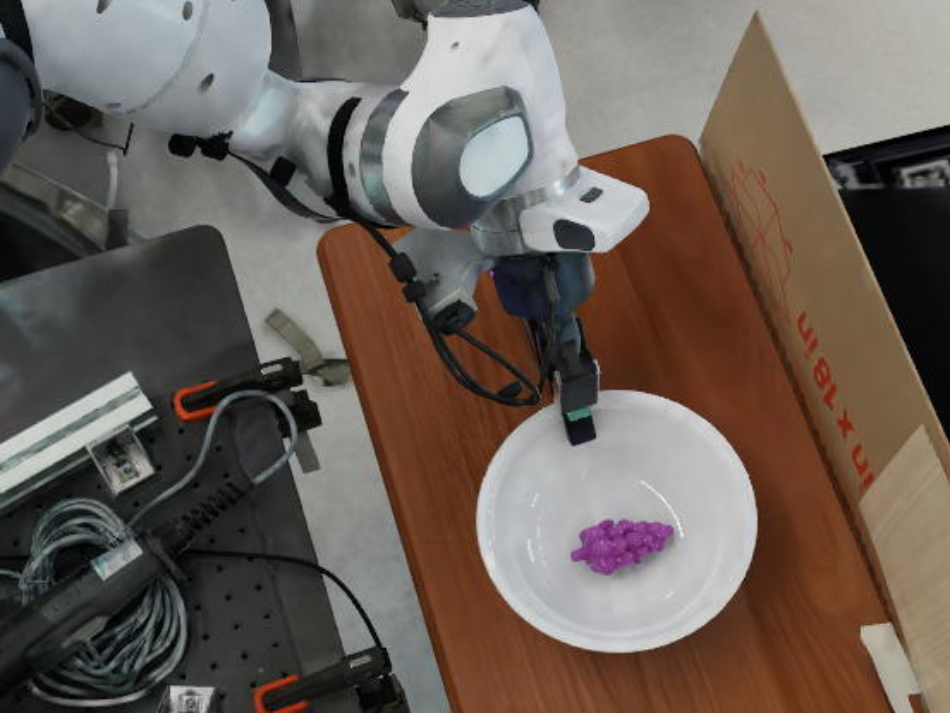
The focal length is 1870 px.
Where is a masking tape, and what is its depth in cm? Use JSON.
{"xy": [889, 643], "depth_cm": 143.8}
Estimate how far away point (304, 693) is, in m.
1.449
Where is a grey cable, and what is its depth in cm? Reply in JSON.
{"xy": [164, 590], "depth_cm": 148.9}
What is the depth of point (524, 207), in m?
1.311
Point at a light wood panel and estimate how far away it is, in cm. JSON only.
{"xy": [925, 528], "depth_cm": 139.4}
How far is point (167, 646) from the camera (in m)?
1.479
